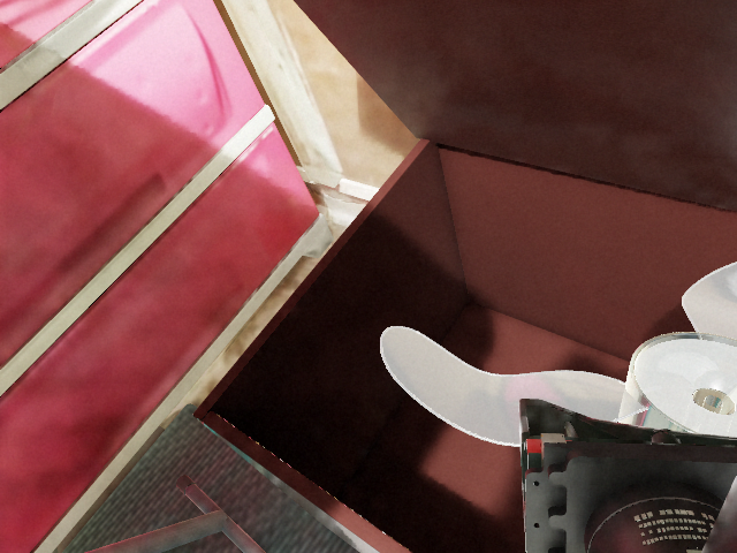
the spot at [545, 331] camera depth: 30 inches
the spot at [182, 366] camera depth: 33 inches
the spot at [235, 327] camera depth: 35 inches
